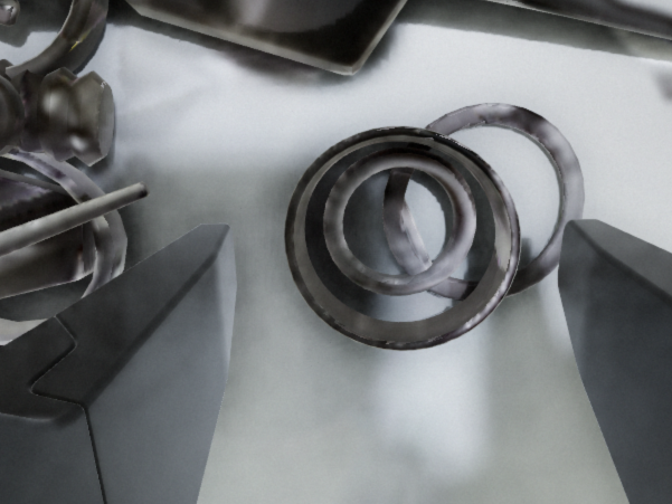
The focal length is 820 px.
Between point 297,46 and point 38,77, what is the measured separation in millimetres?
38

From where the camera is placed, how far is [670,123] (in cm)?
13.0

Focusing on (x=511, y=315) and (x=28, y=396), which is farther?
(x=511, y=315)

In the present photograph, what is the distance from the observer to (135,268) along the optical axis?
3.60 inches

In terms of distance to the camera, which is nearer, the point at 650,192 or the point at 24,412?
the point at 24,412

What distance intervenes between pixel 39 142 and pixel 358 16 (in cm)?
5.0

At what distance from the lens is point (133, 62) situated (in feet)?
0.420

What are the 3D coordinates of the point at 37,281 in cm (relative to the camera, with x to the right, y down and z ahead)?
(-4.5, 0.4, 12.4)

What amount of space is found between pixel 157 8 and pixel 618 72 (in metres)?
0.071

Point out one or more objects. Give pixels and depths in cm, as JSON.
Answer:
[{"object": "metal bearing cup", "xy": [420, 270], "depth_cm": 13.0}]

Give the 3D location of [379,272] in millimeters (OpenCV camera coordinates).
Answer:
(7, 3, 134)

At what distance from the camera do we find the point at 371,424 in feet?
0.452

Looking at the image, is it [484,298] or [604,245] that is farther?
[484,298]

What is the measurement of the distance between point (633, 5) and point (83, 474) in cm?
9.6

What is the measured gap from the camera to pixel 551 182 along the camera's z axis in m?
0.131

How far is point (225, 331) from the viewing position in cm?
10.3

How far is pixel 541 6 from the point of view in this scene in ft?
0.375

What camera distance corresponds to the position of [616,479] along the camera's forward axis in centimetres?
13.9
